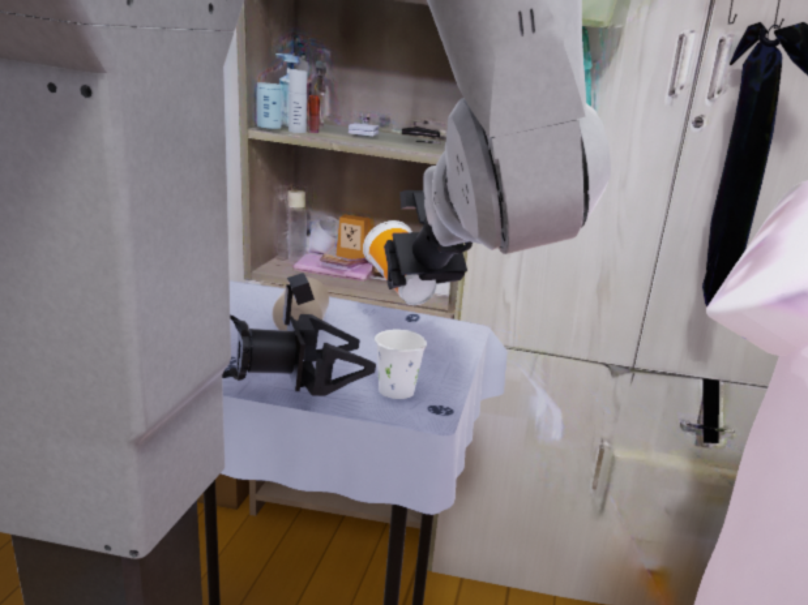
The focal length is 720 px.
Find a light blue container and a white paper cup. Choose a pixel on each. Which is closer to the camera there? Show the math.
Light blue container: pixel (266, 108), depth ≈ 149.9 cm
White paper cup: pixel (401, 346), depth ≈ 104.3 cm
Compare the depths: 104.3 < 149.9
Answer: white paper cup
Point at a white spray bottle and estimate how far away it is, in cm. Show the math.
Position in the image: (295, 97)
Opposite edges: (297, 70), (297, 132)
Apparent size = 132 - 70 = 62 px
Real size ≈ 12.4 cm
Distance = focal length × real size / apparent size = 720 × 12.4 / 62 = 144.0 cm
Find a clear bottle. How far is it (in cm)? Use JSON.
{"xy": [296, 222], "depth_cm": 172.5}
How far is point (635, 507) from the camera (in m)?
1.69
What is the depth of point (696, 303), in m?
1.47
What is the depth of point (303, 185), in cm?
182.1
